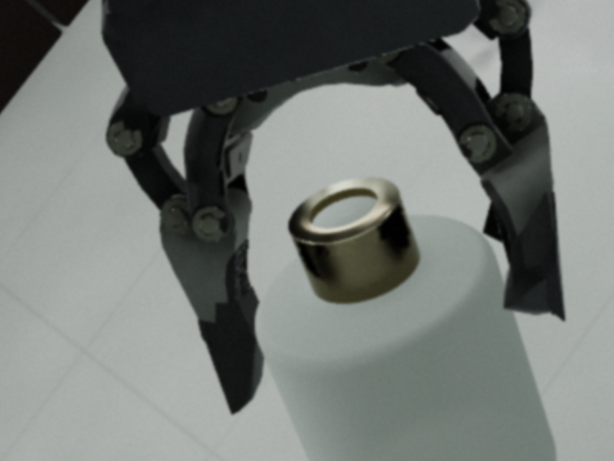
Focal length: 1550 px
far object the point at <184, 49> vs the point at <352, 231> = The point at <352, 231>.
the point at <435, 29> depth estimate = 28.6 cm.
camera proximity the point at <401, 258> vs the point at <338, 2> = The point at <338, 2>.
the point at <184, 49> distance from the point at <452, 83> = 10.1 cm.
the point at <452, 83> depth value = 36.9 cm.
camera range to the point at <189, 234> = 40.1 cm.
